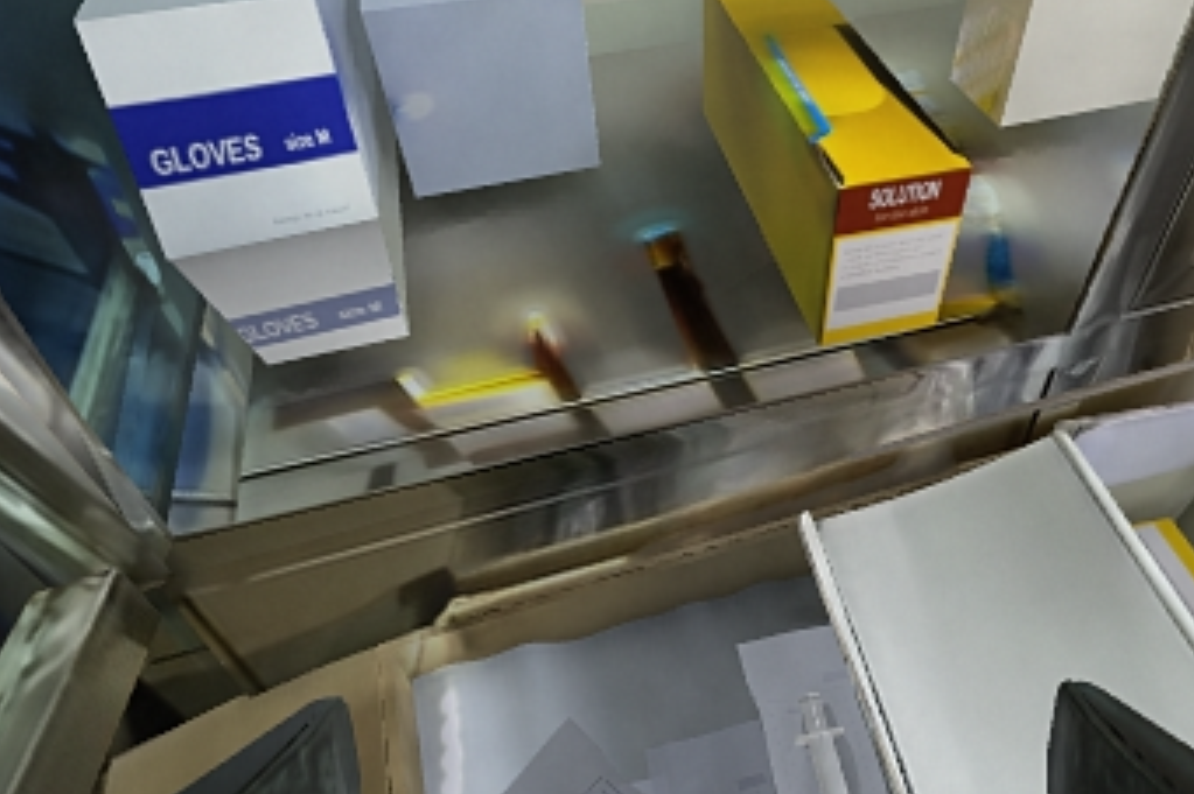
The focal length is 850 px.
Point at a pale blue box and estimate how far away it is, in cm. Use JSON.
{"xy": [502, 96], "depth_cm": 42.8}
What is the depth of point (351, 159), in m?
0.361
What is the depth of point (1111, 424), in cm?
34.2
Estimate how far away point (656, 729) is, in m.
0.357
